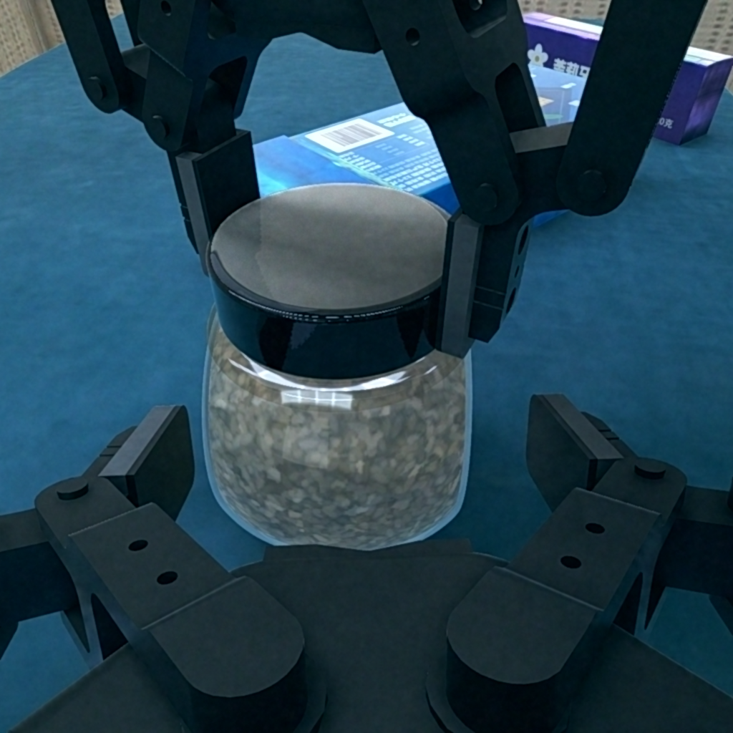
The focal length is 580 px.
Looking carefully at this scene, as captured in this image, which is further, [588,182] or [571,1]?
[571,1]

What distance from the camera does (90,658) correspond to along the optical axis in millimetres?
91

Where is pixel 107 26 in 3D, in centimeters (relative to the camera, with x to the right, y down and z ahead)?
(-5.9, -7.7, 13.2)

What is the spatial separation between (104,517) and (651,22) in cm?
11.0

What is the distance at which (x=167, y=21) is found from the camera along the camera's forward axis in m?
0.11

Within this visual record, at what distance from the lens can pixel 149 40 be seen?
119 millimetres

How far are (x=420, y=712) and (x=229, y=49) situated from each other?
131 mm

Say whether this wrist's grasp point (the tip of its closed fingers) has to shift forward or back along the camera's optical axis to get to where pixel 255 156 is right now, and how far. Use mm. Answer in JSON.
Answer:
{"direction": "forward", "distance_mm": 141}

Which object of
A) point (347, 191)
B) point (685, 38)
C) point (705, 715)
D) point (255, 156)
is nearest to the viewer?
point (705, 715)

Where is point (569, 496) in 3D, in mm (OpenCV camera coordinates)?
(30, 19, 87)

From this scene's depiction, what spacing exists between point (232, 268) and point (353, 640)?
0.310 ft

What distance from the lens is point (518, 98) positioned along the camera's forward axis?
11.5cm

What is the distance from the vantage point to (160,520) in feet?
0.27

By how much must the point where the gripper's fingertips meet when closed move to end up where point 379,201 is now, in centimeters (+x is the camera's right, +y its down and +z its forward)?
(0.5, -6.2, 1.0)

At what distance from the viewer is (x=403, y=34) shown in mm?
94

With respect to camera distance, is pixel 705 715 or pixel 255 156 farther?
pixel 255 156

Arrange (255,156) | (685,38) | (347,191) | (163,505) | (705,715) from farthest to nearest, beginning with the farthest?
1. (255,156)
2. (347,191)
3. (163,505)
4. (685,38)
5. (705,715)

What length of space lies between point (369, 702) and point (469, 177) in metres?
0.09

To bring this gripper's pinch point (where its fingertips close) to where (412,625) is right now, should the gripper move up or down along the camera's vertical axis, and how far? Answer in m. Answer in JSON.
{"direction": "down", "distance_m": 0.016}

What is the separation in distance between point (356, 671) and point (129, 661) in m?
0.03

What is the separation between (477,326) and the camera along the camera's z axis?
0.446 ft

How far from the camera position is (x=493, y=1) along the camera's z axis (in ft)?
0.36

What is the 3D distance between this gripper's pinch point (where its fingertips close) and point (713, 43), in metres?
1.20

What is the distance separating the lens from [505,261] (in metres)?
0.12

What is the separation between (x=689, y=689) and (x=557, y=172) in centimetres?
8.2

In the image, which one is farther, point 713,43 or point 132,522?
point 713,43

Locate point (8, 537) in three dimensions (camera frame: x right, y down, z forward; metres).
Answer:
(-0.060, 0.028, 0.097)
